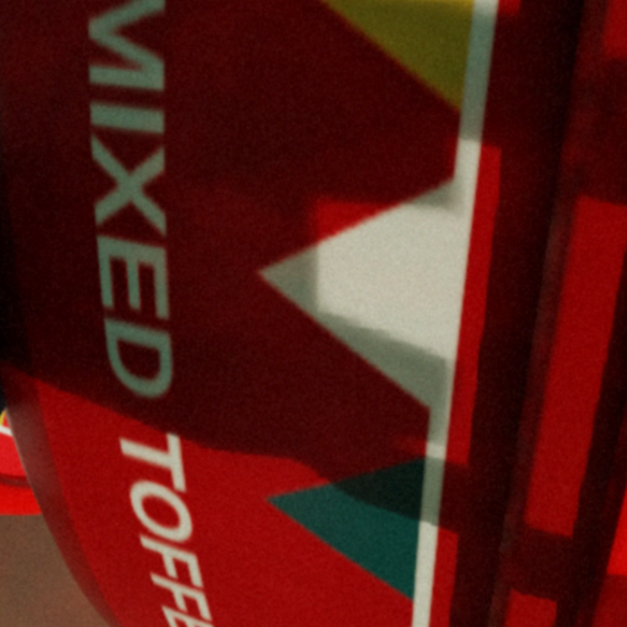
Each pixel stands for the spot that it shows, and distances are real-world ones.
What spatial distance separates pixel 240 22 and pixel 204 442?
0.032 m

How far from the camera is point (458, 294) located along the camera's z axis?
0.191ft

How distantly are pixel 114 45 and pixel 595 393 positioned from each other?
38 millimetres

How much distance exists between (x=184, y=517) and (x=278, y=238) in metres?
0.029

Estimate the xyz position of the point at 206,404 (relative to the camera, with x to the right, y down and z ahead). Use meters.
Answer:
(-0.008, 0.007, 0.069)

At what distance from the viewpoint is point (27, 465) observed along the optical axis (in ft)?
0.278

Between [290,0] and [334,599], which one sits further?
[334,599]

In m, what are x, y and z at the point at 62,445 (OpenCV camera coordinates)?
(-0.022, 0.011, 0.079)

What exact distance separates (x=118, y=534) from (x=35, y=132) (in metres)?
0.038

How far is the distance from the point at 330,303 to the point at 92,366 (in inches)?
0.86

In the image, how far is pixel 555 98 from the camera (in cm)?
5.2

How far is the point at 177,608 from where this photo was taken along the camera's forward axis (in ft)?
0.292

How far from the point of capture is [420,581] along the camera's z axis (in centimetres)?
7.2

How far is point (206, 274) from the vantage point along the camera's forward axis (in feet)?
0.209

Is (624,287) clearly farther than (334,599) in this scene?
No

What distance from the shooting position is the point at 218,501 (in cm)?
7.4

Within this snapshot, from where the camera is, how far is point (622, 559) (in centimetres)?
5.7

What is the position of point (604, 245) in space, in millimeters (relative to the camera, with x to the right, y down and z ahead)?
(16, -4, 51)

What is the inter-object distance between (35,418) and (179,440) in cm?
1.5

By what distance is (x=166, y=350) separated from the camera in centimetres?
6.8
